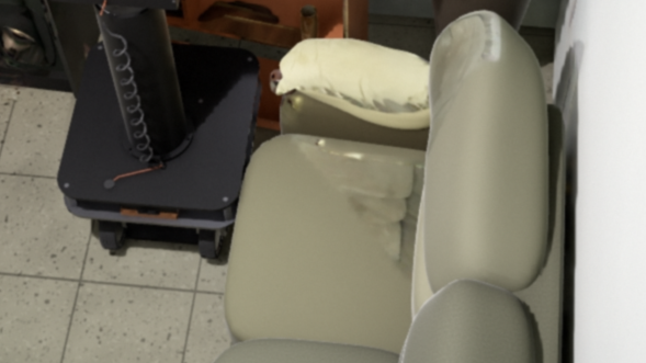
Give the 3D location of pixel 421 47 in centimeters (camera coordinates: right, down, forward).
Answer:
(30.7, -41.6, 421.0)

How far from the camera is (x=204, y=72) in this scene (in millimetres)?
3720

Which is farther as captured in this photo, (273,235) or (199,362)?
(199,362)

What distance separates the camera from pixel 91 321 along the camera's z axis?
374.3cm

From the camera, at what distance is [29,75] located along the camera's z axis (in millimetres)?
4095

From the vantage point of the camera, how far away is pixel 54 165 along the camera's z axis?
401.6cm

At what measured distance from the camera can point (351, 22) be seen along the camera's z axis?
3540 millimetres

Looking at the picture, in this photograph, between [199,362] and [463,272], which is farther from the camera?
[199,362]

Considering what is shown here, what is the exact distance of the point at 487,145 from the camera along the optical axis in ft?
9.944

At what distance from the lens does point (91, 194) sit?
11.562ft

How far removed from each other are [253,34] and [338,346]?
0.915 meters

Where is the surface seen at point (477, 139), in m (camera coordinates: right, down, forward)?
(0.347, -0.094, 3.040)

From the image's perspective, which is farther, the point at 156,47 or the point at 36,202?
the point at 36,202

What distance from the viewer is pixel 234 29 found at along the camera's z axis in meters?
3.669

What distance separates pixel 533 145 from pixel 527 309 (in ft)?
1.271

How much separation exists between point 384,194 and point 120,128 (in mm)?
738

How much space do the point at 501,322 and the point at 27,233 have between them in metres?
1.622

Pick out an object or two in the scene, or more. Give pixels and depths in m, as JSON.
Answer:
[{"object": "cream padded armrest", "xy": [307, 67], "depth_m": 3.445}]
